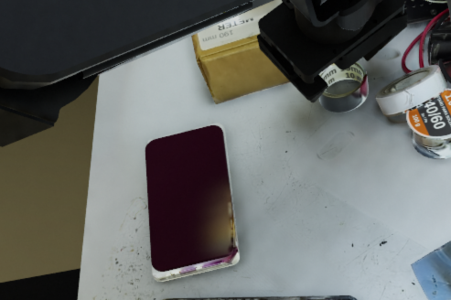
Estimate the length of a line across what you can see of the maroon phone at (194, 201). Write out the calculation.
True size ≈ 7.4 cm
Opposite edges: (148, 207), (232, 197)
Size in the image = √((232 - 148)² + (207 - 197)²) = 85 px
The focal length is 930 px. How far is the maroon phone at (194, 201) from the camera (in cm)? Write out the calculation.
Distance from the camera = focal length · true size / size in the image = 930 · 7.4 / 85 = 81.0 cm
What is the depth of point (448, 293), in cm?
70.3
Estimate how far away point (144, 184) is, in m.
0.822
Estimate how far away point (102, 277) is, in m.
0.772
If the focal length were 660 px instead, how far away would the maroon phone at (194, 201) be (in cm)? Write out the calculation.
Distance from the camera = focal length · true size / size in the image = 660 · 7.4 / 85 = 57.5 cm
